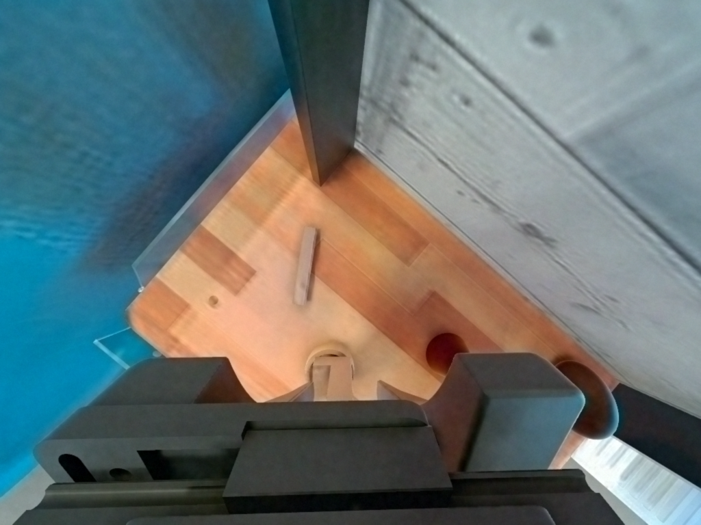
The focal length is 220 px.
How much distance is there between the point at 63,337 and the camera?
0.247m

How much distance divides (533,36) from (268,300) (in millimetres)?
206

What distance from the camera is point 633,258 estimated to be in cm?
9.5

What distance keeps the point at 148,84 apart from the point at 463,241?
269 mm

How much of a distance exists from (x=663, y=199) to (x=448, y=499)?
10.9 cm

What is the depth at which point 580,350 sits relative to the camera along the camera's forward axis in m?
0.205

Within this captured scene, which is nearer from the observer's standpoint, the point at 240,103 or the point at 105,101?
the point at 105,101

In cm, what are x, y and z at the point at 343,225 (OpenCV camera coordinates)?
(-0.6, -3.2, 19.6)

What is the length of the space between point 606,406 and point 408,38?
269mm

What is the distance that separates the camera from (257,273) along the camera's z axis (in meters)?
0.194

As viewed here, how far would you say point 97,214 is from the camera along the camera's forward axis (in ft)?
0.615

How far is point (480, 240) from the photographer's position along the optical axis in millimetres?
175

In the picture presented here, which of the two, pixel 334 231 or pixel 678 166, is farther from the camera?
pixel 334 231

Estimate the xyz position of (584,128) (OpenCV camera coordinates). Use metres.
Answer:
(0.074, -0.042, 0.070)

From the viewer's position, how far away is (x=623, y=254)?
97 millimetres

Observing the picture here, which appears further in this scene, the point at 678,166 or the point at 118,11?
the point at 118,11

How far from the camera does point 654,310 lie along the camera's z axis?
0.110 meters
